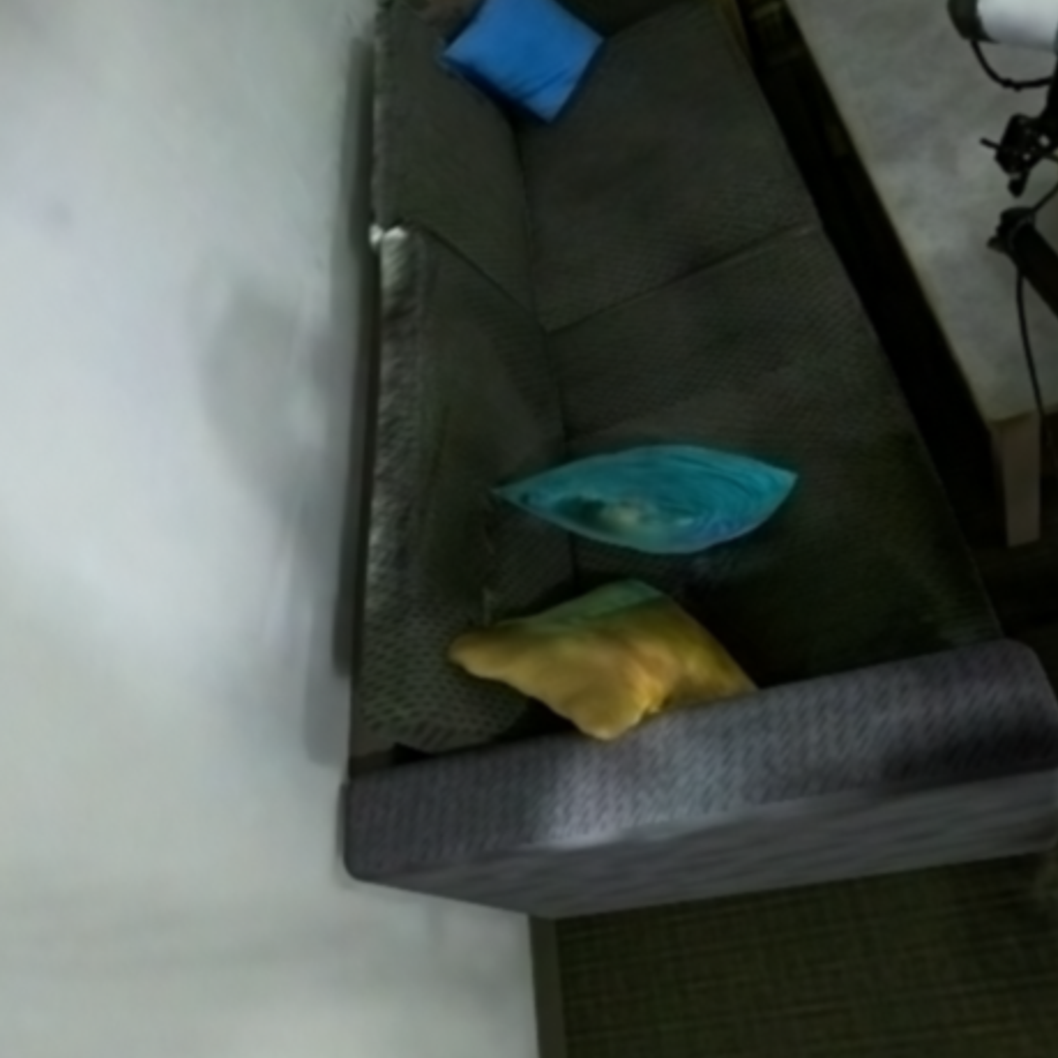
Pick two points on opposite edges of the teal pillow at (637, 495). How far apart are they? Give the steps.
True size ≈ 36.0 cm
Opposite edges: (498, 486), (778, 506)
Apparent size = sqrt((778 - 498)^2 + (506 - 486)^2) = 281 px
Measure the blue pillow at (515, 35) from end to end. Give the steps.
True size ≈ 25.4 cm
Opposite edges: (479, 9), (577, 80)
Apparent size = sqrt((577 - 479)^2 + (80 - 9)^2) = 121 px
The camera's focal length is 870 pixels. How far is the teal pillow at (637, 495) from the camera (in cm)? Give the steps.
Depth = focal length * true size / apparent size = 870 * 36.0 / 281 = 111.5 cm
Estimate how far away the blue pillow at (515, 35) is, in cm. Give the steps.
Depth = focal length * true size / apparent size = 870 * 25.4 / 121 = 182.6 cm
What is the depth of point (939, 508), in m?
1.132
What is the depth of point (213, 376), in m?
1.121
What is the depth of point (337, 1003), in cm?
96.8
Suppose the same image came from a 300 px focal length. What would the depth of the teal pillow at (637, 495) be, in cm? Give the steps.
Depth = focal length * true size / apparent size = 300 * 36.0 / 281 = 38.4 cm
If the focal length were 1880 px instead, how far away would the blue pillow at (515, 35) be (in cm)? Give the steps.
Depth = focal length * true size / apparent size = 1880 * 25.4 / 121 = 394.6 cm
